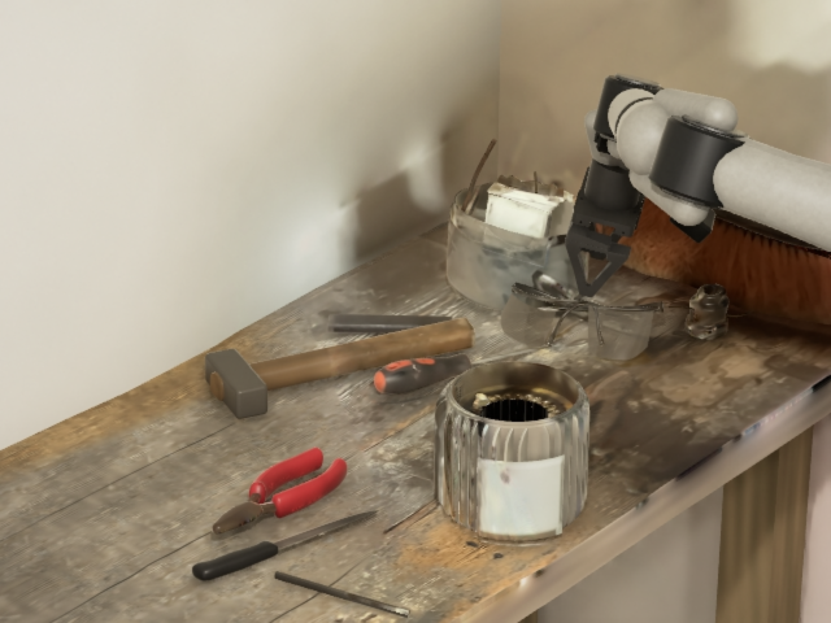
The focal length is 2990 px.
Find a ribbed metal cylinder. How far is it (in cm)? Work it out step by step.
Position in the image: (523, 454)
Opposite edges: (433, 451), (588, 451)
Apparent size = 588 - 433 = 155 px
Physical size: about 15.0 cm
Depth = focal length * physical size / apparent size = 2990 * 15.0 / 155 = 289.4 cm
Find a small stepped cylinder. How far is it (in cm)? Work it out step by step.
Position in the image: (713, 318)
Opposite edges: (706, 338), (709, 284)
Apparent size = sqrt((709 - 706)^2 + (338 - 284)^2) = 54 px
Physical size: about 6.0 cm
Depth = focal length * physical size / apparent size = 2990 * 6.0 / 54 = 332.2 cm
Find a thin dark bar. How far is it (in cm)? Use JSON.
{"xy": [369, 604], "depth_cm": 274.5}
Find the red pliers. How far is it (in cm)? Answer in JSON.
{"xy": [269, 476], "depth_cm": 292.1}
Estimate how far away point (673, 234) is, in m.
3.305
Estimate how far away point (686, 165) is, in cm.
265.4
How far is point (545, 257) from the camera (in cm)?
325.0
